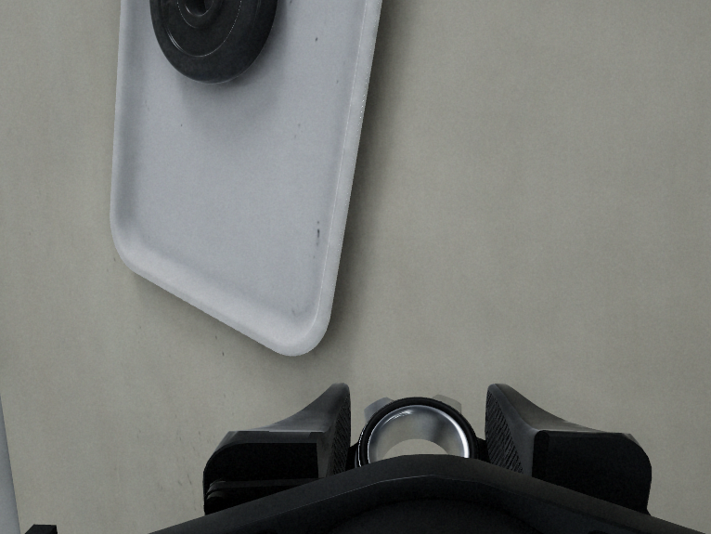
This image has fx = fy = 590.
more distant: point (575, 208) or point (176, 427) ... Point (176, 427).
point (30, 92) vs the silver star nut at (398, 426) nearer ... The silver star nut at (398, 426).
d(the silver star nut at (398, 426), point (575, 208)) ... 10.3 cm.
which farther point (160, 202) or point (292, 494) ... Point (160, 202).
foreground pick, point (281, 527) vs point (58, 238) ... Point (281, 527).
